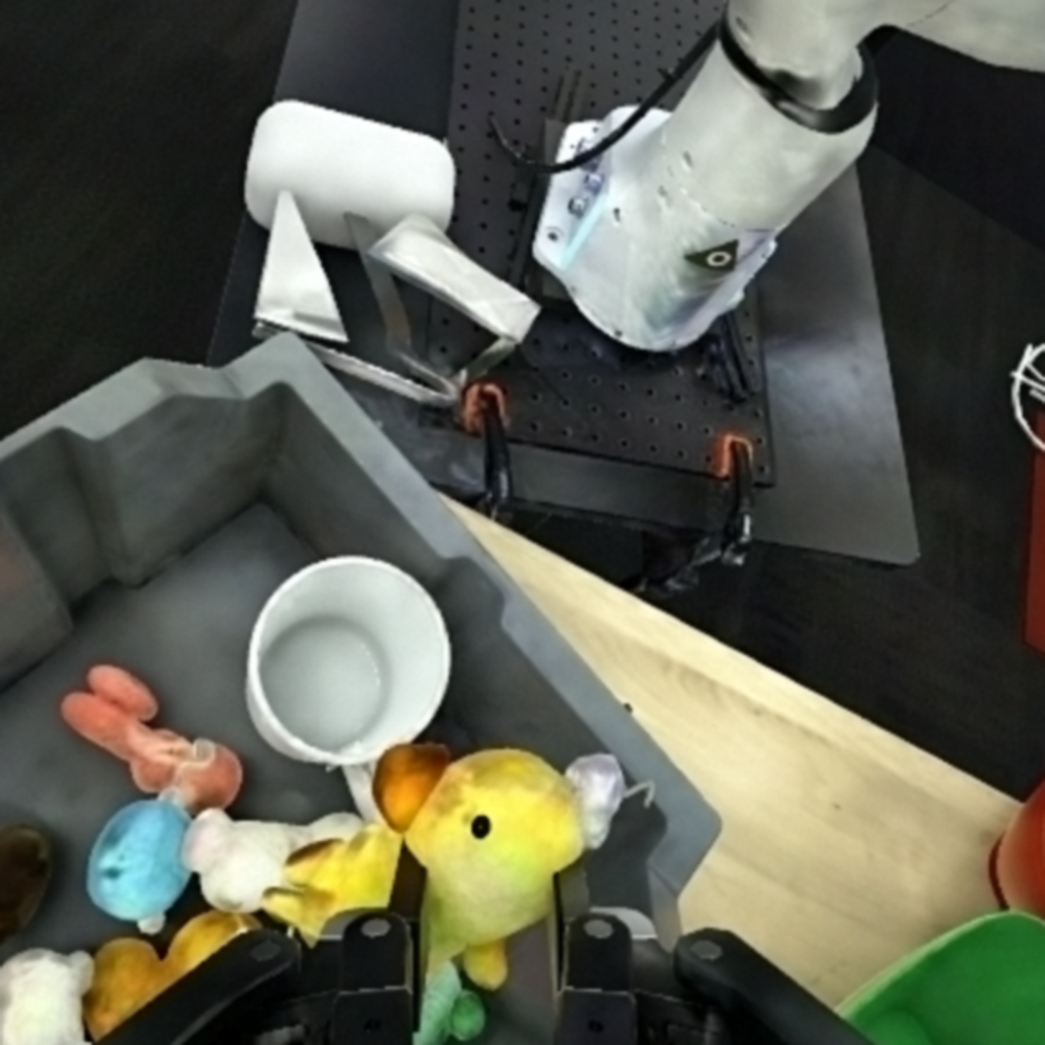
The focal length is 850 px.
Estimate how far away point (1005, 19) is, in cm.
40.9
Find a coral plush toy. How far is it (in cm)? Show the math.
Pixel: (105, 714)
Edges: (86, 693), (229, 803)
Size in the image = √((229 − 86)² + (803 − 693)²) = 180 px
Physical size ≈ 7.4 cm
Distance from the camera = focal length × physical size / size in the image = 850 × 7.4 / 180 = 34.9 cm
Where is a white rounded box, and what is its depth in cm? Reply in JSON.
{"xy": [355, 200], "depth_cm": 61.1}
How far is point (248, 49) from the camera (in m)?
1.72
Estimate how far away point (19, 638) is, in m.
0.34
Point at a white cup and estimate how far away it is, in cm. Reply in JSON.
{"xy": [381, 684], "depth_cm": 41.6}
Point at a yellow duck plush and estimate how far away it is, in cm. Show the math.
Pixel: (503, 852)
Edges: (374, 776), (543, 917)
Size in the image = √((543 − 374)² + (917 − 776)²) = 220 px
Physical size ≈ 4.6 cm
Distance from the camera = focal length × physical size / size in the image = 850 × 4.6 / 220 = 17.8 cm
